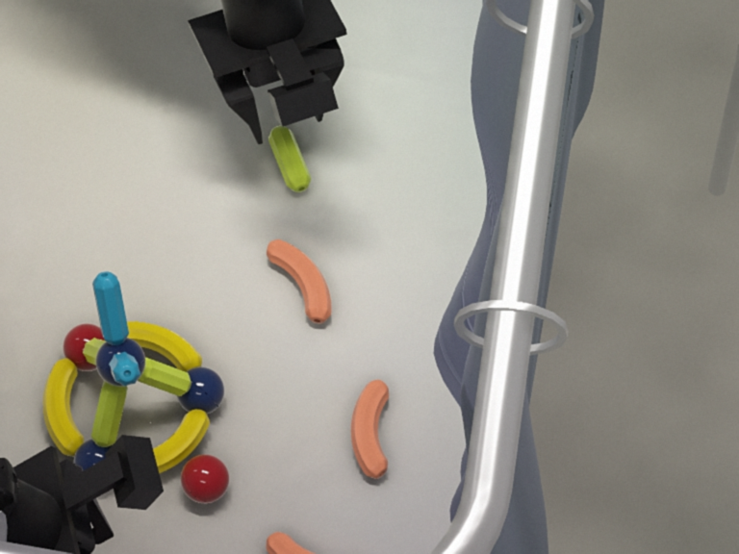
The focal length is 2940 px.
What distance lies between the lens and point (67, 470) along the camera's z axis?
6.580ft

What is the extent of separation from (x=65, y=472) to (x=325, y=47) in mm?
371

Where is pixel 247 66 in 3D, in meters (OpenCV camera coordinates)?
(-0.088, -0.151, 2.115)

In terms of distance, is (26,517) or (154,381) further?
(154,381)

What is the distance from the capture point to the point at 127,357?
2022mm

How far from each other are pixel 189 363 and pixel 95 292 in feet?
0.423

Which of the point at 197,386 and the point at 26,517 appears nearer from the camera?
the point at 26,517

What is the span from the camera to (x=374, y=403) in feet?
7.019

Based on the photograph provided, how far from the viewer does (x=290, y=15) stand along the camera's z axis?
2107 mm

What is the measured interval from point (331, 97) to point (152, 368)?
23.1 centimetres

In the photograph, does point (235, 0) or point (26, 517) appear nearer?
point (26, 517)

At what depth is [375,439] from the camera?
6.989ft

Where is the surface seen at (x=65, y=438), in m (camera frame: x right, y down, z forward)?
(-0.219, 0.116, 2.120)

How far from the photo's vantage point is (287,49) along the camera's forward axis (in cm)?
209.1

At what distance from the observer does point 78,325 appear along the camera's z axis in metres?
2.156

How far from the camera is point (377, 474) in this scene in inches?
83.46

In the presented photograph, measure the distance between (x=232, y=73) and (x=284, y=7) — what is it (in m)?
0.072

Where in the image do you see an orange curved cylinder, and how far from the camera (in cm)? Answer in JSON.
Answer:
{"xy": [314, 308], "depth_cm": 217.2}

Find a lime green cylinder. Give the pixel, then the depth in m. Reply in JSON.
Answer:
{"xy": [292, 154], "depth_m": 2.226}
